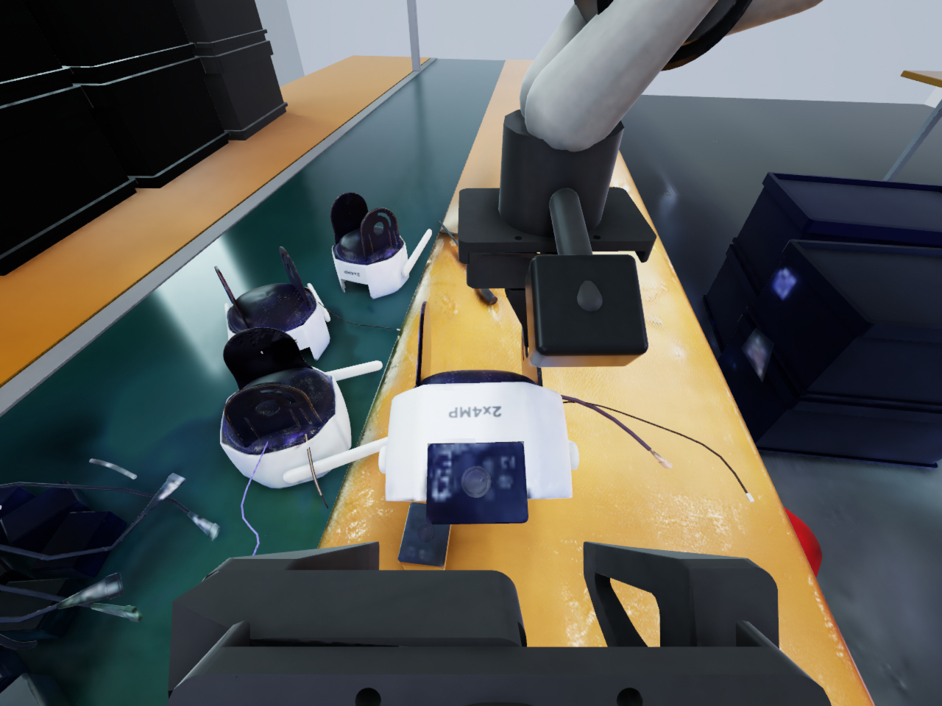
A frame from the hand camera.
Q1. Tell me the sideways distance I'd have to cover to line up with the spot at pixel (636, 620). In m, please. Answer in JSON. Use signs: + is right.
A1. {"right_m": 0.137}

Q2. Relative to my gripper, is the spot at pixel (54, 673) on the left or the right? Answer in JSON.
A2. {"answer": "left"}

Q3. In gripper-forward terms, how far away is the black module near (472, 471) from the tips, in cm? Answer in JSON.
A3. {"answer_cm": 4.5}

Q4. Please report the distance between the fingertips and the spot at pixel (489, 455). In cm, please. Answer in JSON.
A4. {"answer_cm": 5.7}

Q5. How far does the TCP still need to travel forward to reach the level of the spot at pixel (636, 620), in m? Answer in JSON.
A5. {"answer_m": 0.172}

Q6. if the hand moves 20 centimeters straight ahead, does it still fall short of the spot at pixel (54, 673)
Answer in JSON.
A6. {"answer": false}

